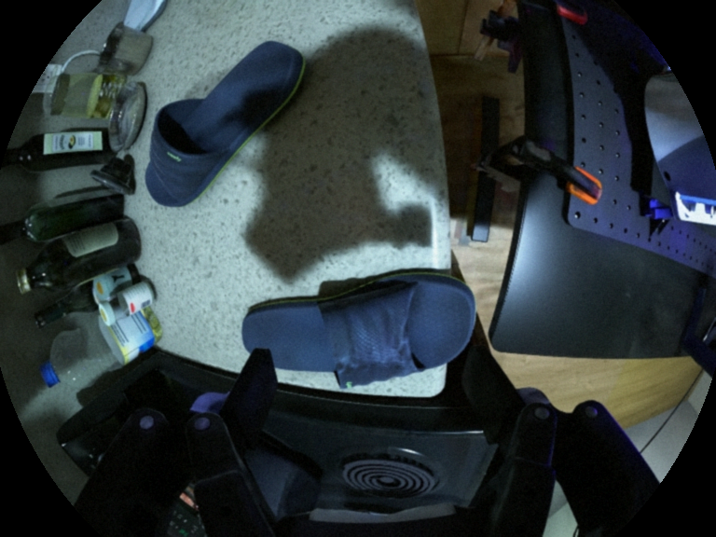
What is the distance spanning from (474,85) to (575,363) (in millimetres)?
1555

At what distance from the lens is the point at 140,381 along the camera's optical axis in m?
0.324

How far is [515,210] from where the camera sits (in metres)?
0.938

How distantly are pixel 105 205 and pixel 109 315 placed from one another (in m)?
0.200

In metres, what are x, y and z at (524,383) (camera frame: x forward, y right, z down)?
(1.156, 0.961, 0.665)

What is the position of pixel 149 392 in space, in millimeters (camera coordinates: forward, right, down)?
(338, -405, 242)

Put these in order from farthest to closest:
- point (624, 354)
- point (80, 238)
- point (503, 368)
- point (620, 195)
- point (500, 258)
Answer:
point (503, 368)
point (500, 258)
point (80, 238)
point (624, 354)
point (620, 195)

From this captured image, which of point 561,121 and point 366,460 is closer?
point 561,121

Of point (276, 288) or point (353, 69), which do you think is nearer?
point (353, 69)

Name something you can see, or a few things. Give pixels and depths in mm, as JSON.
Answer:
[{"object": "shallow steel bowl", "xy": [127, 115], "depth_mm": 272}, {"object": "olive oil bottle", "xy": [101, 251], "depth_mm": 259}, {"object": "dark green bottle", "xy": [84, 205], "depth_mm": 245}, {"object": "black round lid", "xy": [121, 170], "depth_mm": 271}, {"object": "clear plastic bottle", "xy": [103, 343], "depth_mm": 270}, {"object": "navy slipper", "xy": [422, 315], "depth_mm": 234}]

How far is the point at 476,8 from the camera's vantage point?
398 millimetres

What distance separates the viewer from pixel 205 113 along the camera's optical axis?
22.5 centimetres

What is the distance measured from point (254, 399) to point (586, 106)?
13.26 inches

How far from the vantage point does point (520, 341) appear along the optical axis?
0.240m

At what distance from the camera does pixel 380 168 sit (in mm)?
221

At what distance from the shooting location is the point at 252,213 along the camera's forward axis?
0.268 meters

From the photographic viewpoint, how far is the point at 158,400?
0.355 m

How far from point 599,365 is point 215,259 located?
1917 millimetres
